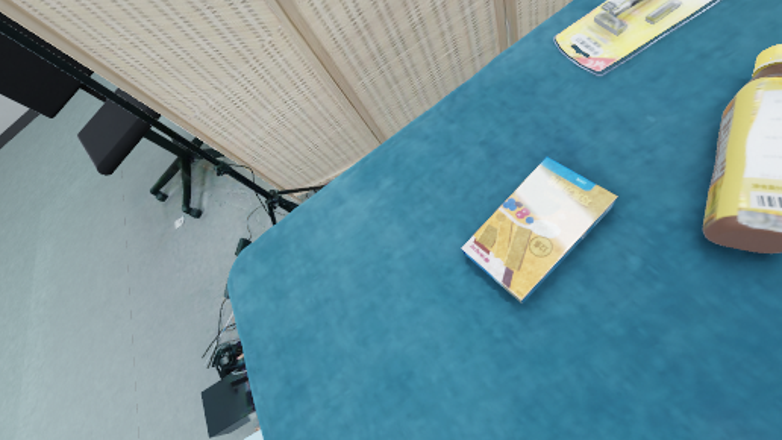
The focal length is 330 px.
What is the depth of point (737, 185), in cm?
29.2
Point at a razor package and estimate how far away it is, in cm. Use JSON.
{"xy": [597, 31], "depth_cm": 46.0}
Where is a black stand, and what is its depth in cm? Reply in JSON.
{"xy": [278, 199], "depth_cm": 105.6}
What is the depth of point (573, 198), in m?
0.37
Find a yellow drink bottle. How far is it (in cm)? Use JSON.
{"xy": [764, 193], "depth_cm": 27.9}
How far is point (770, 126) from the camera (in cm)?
29.5
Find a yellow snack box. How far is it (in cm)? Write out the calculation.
Pixel: (534, 234)
Endpoints: (491, 276), (583, 177)
Size in the image = sqrt((583 - 491)^2 + (276 - 177)^2) = 135 px
Real size: about 15.2 cm
Depth = focal length * real size / size in the image = 330 * 15.2 / 135 = 37.2 cm
